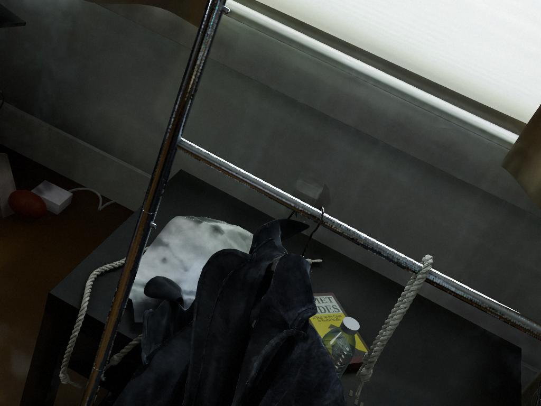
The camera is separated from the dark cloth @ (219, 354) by 3.6 feet.
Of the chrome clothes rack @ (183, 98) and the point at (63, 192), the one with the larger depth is the point at (63, 192).
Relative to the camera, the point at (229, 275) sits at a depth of 3.6 feet.
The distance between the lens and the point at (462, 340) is 5.1 feet.
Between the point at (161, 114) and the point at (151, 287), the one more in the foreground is the point at (151, 287).
